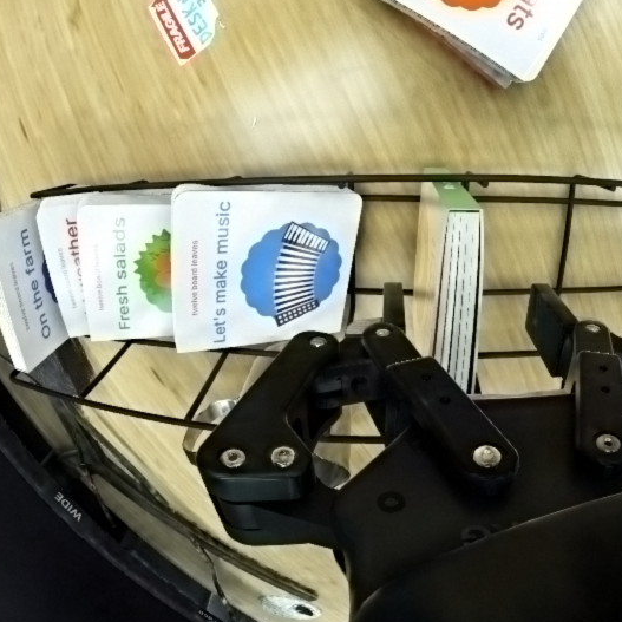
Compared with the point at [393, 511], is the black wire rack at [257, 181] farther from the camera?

yes

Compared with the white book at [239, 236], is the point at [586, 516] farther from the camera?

no

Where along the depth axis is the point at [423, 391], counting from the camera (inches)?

about 3.5 inches

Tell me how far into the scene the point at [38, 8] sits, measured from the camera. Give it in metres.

about 0.211 metres

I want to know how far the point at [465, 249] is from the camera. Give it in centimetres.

about 13.6 centimetres

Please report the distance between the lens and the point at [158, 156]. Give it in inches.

about 9.7 inches

